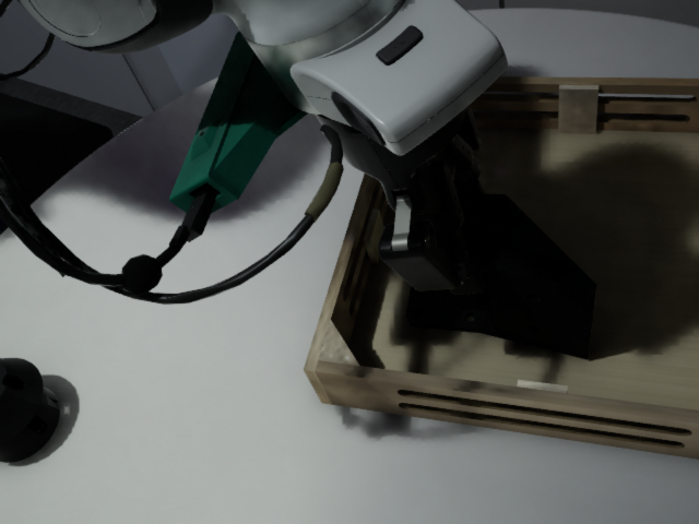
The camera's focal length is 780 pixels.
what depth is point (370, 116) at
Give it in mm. Close to 325 mm.
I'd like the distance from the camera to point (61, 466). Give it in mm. Point (61, 466) sits about 570 mm away.
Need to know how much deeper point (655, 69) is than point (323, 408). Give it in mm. 120 mm.
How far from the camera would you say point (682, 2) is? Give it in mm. Around 1031 mm.
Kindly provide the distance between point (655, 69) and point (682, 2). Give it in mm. approx 436 mm
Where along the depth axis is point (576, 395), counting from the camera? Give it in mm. 465 mm, roughly.
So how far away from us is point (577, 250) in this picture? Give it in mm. 582 mm from the camera.
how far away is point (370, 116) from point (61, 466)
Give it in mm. It comes to 390 mm.
